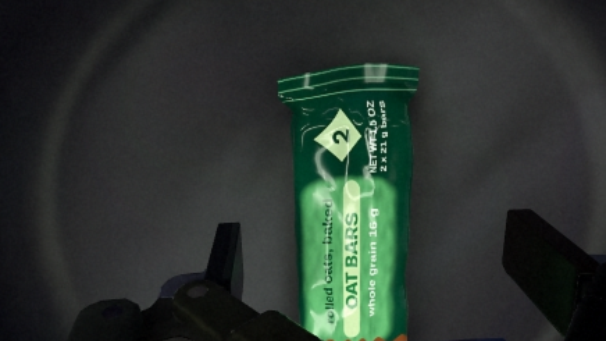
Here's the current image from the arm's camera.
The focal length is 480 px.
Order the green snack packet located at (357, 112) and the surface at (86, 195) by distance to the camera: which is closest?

the green snack packet located at (357, 112)

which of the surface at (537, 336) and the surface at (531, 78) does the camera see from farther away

the surface at (537, 336)

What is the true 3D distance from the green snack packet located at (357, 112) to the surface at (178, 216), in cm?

8.3 cm

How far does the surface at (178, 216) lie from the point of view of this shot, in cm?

18.9 cm

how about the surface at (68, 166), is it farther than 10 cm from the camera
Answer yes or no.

yes

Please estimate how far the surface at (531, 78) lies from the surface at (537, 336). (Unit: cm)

11.3 cm

